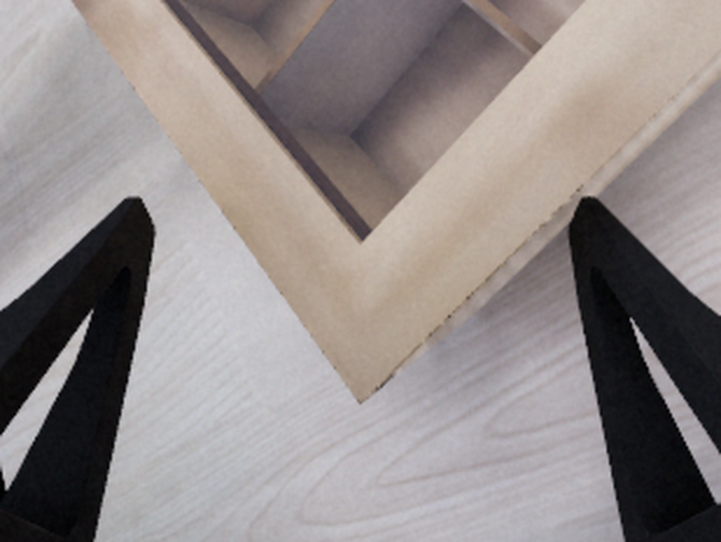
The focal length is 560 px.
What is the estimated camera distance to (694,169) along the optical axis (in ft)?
0.551

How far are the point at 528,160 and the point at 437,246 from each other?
2.6cm

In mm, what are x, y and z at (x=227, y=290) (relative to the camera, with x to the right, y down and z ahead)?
(-58, 1, 260)

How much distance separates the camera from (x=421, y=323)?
0.123 metres

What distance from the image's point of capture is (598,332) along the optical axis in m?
0.126

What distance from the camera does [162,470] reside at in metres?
0.292

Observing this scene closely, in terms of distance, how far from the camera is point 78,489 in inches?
4.88

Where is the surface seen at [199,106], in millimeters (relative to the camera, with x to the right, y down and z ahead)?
(-42, -46, 142)

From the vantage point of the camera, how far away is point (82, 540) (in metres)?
0.127

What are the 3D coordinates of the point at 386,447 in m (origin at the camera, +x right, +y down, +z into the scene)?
(0.010, 0.056, 0.235)

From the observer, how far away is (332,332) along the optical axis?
133mm

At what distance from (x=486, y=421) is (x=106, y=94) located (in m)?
0.236

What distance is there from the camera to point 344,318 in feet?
0.430

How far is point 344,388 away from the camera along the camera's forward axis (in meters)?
0.239
